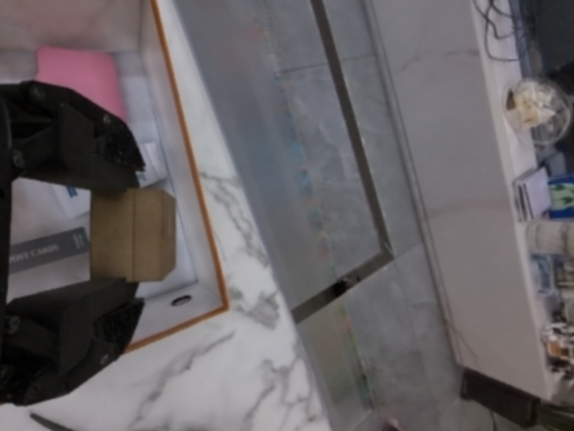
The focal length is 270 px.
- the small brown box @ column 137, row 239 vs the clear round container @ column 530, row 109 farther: the clear round container
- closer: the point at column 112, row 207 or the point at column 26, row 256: the point at column 112, row 207
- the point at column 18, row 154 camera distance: 2.8 inches
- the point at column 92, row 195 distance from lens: 5.6 inches
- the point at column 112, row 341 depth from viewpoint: 4.8 inches
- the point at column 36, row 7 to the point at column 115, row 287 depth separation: 2.5 inches
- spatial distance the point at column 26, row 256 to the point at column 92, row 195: 4.6 inches
